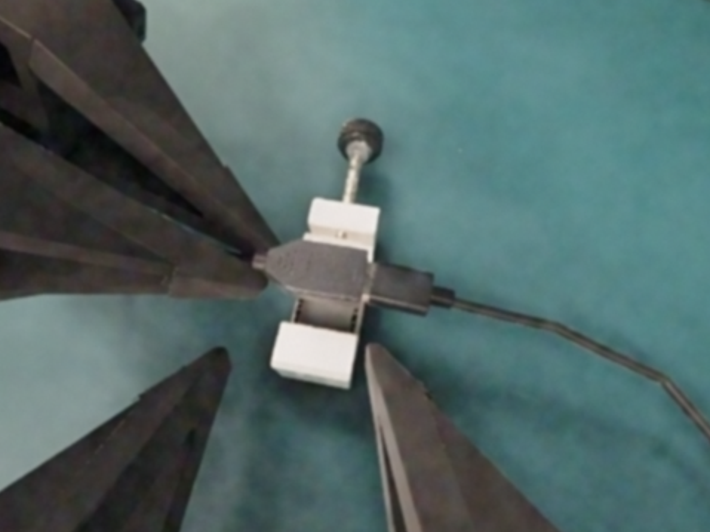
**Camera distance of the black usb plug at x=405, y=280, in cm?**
11.5 cm

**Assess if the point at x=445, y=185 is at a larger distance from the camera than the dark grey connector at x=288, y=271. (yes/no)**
yes

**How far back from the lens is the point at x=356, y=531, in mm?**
116 mm

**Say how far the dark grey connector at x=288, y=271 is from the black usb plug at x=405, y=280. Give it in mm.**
35 mm

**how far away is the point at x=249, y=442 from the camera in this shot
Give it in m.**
0.126 m

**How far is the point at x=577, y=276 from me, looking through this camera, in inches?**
6.2 in

